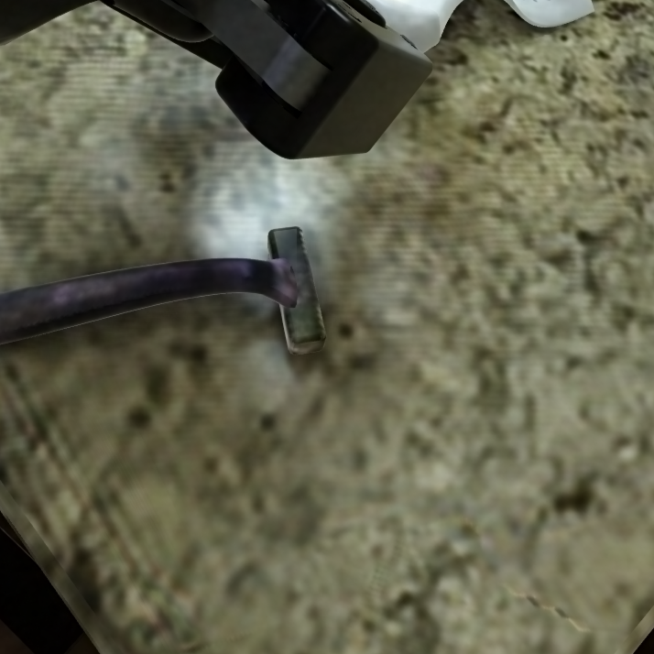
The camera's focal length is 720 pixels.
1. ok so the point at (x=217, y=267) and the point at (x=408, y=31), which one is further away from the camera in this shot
That's the point at (x=408, y=31).
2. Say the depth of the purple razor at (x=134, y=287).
19.4 centimeters or so.
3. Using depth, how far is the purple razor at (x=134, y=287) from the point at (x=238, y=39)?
Estimated: 8.3 centimeters.
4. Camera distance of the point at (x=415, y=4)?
It's 24.5 centimeters away.
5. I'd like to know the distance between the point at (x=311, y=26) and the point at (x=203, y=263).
roughly 8.7 centimeters
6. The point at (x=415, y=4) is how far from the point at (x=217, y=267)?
The distance is about 12.0 centimeters.
